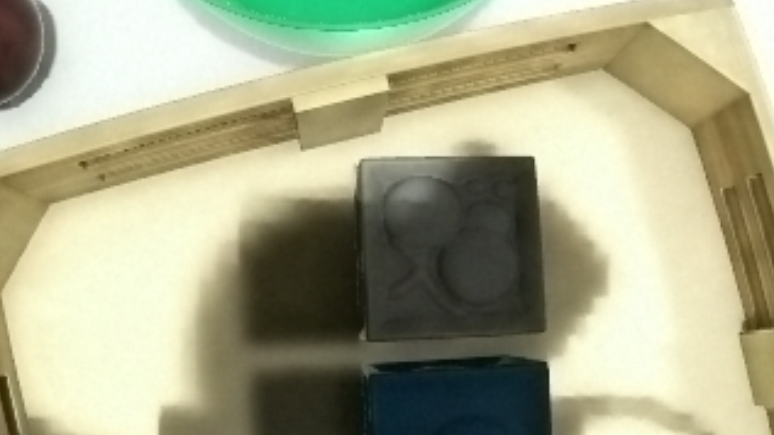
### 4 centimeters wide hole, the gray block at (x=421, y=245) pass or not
no

